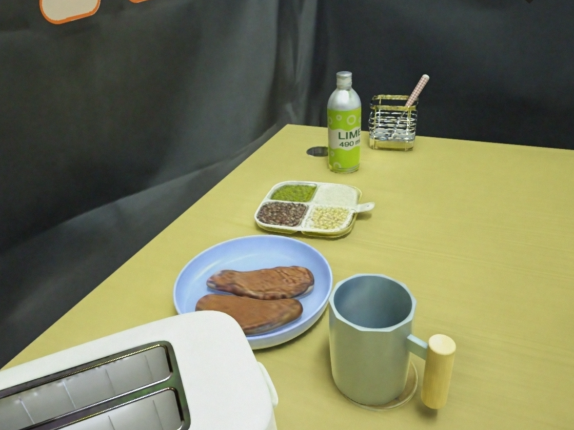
Please report the distance between the lens and the silver wire utensil holder at pixel (402,135). Round it.
Answer:
104 cm.
Is the separation between the grey-green mug at pixel (362,321) and the camera under 40 cm? True or false?
Answer:
False.
So how far is the grey-green mug at pixel (362,321) from the silver wire utensil holder at pixel (402,135)? Round it.
Answer:
65 cm.
In the actual world, the white divided tray at pixel (301,211) is how far from the round coaster at pixel (411,373)? Round it.
Answer:
34 cm.
Pixel (548,219) vs pixel (550,360): is the first one nearer the camera? True or false?
Answer:
False.
Between the round coaster at pixel (411,373) and the green soda bottle at pixel (350,103), how much farther out is the latter? Round it.
Answer:
36 cm.
I need the actual distance from the green soda bottle at pixel (350,103) to pixel (307,207), not the on-screen one. Round it.
Answer:
23 cm.
Compute the depth of the white divided tray at pixel (301,211) in camera coordinates. Round it.
Answer:
76 cm.
